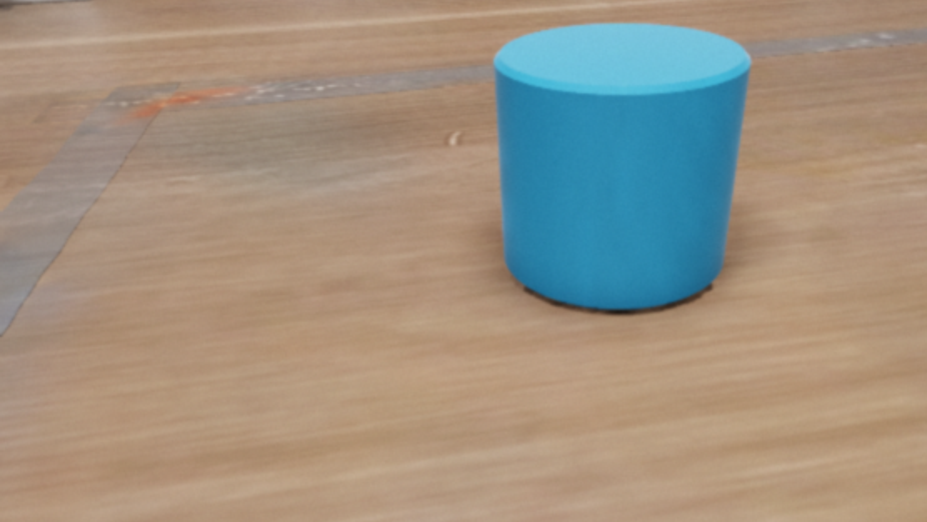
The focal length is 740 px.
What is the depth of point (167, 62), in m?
0.282
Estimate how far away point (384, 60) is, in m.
0.276
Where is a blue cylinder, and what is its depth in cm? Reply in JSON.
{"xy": [639, 235], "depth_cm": 12.2}
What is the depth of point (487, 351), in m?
0.122
